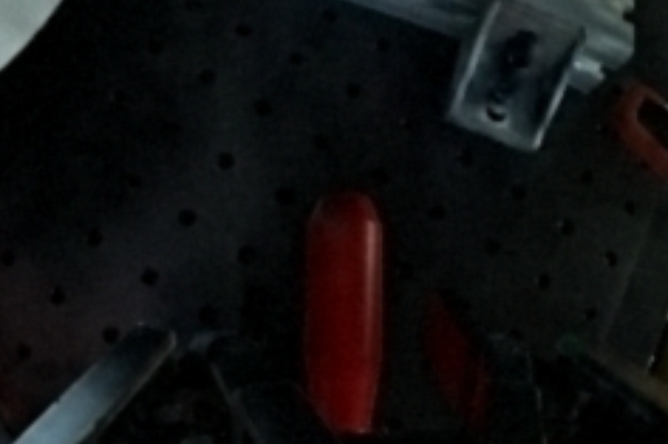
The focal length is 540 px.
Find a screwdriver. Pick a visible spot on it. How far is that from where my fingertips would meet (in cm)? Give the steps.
Where the fingertips would meet: at (347, 312), depth ≈ 17.0 cm
Screwdriver: at (343, 275), depth ≈ 16.4 cm
Ahead = object depth - fingertip depth = 16.4 - 17.0 = -0.6 cm
Right of the fingertips ≈ -0.2 cm
Down from the fingertips ≈ -1.3 cm
Total distance = √(ahead² + right² + down²) = √((-0.6)² + (-0.2)² + (-1.3)²) = 1.4 cm
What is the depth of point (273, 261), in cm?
19.0
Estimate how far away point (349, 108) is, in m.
0.203
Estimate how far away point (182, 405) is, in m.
0.113
